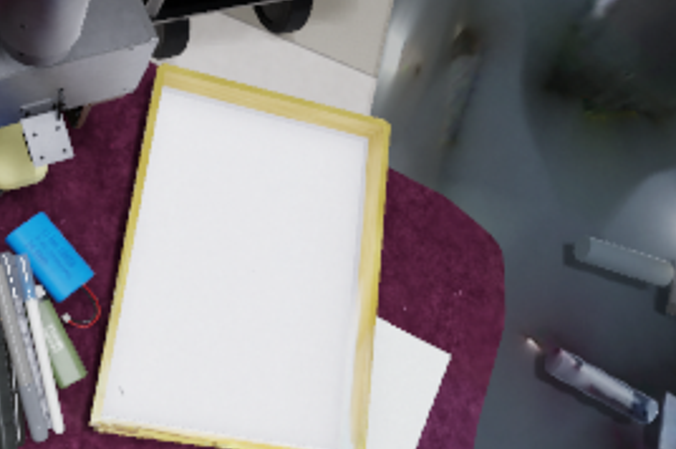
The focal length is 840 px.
The shallow rectangular tray at pixel (293, 367) is roughly 22.7 cm across.
The shallow rectangular tray at pixel (293, 367) appears at a camera distance of 73.8 cm.
